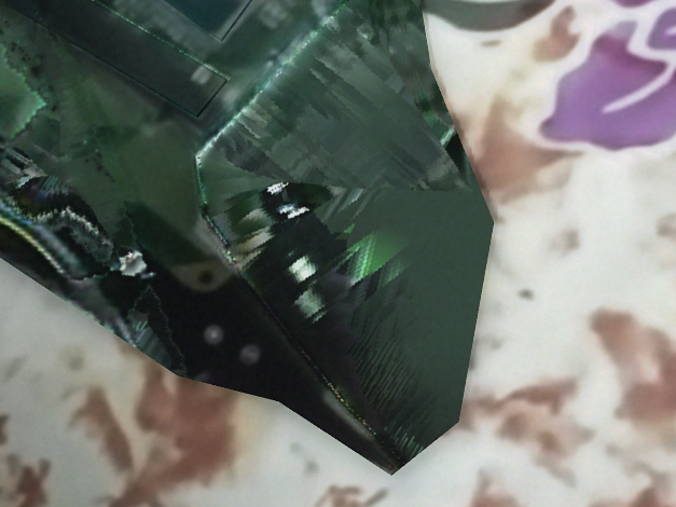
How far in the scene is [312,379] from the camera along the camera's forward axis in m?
0.289

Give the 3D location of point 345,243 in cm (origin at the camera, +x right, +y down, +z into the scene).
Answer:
(0.2, -0.2, 29.5)

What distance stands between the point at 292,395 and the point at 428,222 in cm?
5.1

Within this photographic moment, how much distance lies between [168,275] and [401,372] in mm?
59

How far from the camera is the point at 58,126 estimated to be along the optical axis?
0.983 ft

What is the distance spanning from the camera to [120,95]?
0.987 ft

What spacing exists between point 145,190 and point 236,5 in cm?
5.0

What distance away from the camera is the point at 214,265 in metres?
0.294

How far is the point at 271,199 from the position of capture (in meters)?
0.297

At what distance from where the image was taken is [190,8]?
11.89 inches

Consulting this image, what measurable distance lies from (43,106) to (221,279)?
2.36 inches

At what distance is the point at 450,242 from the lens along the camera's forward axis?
11.58 inches

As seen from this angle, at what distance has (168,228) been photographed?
0.970 feet

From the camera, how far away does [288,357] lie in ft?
0.951

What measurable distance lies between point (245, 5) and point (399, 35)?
1.49 inches

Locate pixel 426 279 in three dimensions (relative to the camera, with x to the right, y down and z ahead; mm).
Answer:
(21, 6, 293)

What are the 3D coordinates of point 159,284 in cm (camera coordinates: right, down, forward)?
(-4.2, 0.7, 29.3)

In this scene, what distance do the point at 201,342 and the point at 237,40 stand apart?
7.3 centimetres
